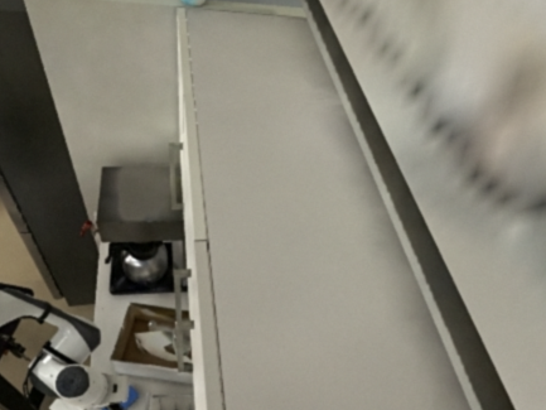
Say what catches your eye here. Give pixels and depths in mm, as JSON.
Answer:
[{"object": "cabinet door", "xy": [204, 324], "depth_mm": 521}, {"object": "coffee pot", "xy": [149, 273], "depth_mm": 1471}]

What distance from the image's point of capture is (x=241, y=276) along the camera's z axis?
57.4 cm

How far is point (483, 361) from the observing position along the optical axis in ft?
1.599

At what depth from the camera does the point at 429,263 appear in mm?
591

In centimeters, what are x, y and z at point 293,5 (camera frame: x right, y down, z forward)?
(5.2, -52.0, 112.2)

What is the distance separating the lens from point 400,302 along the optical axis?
59.1 cm

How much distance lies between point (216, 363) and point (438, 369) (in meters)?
0.290

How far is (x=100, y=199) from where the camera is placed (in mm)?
1212

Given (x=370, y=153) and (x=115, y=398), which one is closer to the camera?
(x=370, y=153)

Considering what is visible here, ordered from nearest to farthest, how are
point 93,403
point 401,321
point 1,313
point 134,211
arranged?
point 401,321, point 1,313, point 93,403, point 134,211

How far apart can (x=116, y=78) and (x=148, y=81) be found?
0.269 ft

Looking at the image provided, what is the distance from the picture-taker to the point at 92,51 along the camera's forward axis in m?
1.068

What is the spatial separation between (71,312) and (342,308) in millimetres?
2161

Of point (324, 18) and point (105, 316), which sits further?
point (105, 316)

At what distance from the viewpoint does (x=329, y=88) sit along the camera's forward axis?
90.9cm

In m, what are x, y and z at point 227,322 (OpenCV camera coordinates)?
(-0.059, 0.152, 0.527)

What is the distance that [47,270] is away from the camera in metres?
1.952

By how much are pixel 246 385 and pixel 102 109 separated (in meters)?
0.984
